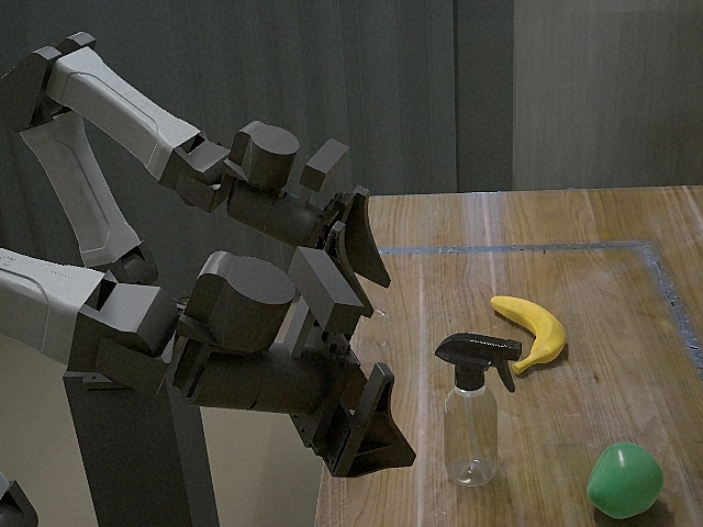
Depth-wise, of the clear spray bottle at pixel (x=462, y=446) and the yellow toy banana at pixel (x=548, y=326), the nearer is the clear spray bottle.
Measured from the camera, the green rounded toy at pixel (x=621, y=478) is 1.01 meters away.
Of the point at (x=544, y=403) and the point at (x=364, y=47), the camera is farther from the point at (x=364, y=47).
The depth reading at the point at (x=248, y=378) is 0.77 meters.
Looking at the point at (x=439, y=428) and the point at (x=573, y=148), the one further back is the point at (x=573, y=148).
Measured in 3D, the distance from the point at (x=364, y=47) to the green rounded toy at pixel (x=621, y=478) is 2.02 meters.
